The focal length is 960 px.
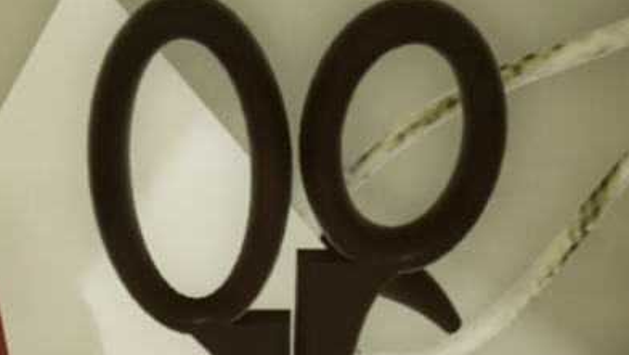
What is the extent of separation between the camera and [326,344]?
0.563 feet

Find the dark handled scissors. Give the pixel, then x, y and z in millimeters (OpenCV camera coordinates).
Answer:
[220, 322], at (-17, 26, 168)

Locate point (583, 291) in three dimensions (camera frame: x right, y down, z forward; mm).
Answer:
(51, 22, 182)

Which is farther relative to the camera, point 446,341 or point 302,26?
point 446,341

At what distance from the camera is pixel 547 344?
0.616 feet

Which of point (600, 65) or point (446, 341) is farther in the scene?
point (446, 341)

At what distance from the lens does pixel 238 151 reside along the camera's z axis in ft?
0.518

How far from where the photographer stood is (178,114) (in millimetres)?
154

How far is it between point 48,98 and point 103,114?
1.1cm

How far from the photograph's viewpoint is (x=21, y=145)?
156 mm

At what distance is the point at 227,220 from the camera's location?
164 millimetres

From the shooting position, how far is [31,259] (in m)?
0.166

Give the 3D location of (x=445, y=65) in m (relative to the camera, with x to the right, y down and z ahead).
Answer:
(0.021, -0.018, 0.160)

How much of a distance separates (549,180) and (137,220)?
72mm

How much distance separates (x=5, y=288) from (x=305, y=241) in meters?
0.054

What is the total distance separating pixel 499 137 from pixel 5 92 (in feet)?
0.265

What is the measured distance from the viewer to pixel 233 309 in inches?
6.56
